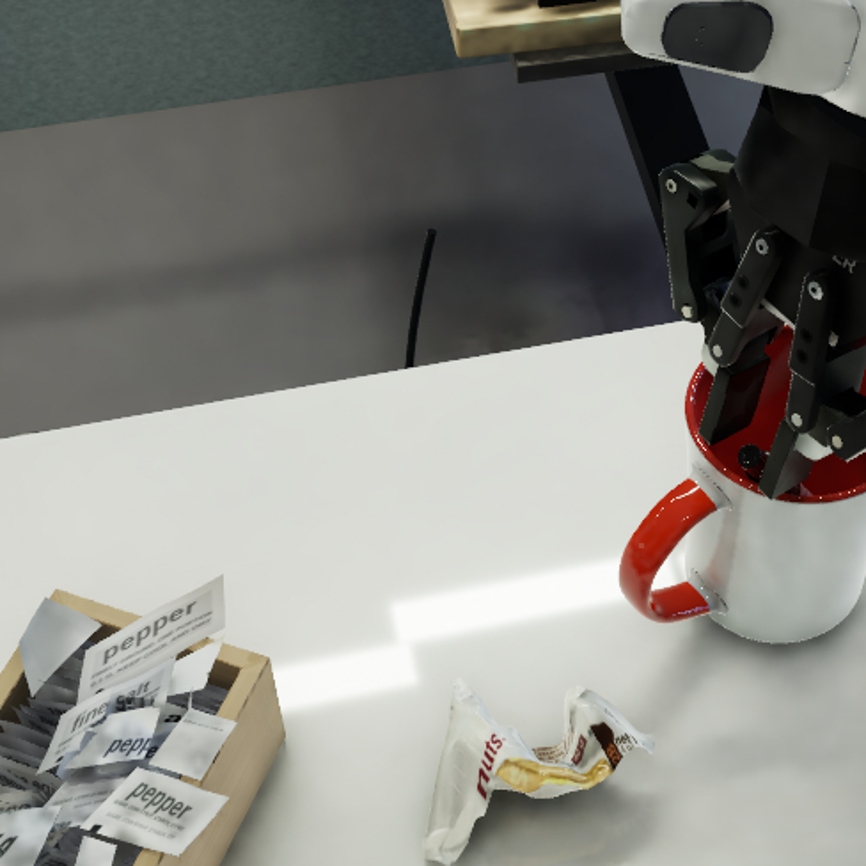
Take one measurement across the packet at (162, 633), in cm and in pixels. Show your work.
True span ≈ 5.9 cm
Opposite edges: (80, 680), (223, 599)
Span in the image = √((223 − 80)² + (680 − 599)²) = 164 px
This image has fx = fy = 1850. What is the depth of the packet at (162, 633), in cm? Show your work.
Depth = focal length × true span / span in the image = 1850 × 5.9 / 164 = 66.6 cm
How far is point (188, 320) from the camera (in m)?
2.019
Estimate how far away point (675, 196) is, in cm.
65.3
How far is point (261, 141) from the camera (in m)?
2.210
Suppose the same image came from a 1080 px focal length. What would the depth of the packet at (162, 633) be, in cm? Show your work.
Depth = focal length × true span / span in the image = 1080 × 5.9 / 164 = 38.9 cm
